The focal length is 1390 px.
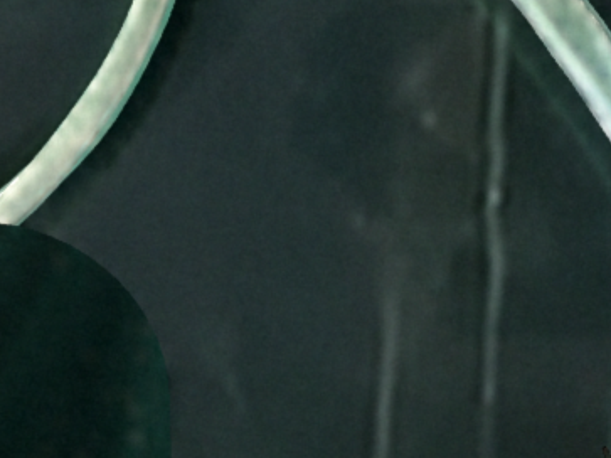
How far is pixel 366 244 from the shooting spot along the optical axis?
196 millimetres

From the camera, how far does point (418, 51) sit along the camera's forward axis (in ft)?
0.638

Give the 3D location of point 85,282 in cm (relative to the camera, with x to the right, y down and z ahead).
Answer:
(-0.7, 0.2, 4.3)

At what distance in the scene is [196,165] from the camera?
197mm

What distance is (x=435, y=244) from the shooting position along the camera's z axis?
0.195 m

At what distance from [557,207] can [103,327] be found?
0.158 metres

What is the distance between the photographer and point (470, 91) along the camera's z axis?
0.637 feet

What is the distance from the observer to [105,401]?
0.039 m

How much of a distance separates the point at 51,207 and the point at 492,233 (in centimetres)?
6.2

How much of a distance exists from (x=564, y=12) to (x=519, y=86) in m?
0.013

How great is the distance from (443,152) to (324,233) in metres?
0.020

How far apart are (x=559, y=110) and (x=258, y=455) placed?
0.064m

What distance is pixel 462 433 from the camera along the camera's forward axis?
19.5 centimetres

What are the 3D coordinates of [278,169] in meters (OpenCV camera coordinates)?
(-0.004, -0.008, 0.196)

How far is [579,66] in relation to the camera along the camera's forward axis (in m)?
0.187

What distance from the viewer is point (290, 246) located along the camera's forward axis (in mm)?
196

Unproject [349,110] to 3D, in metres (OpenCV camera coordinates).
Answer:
(0.006, -0.017, 0.195)
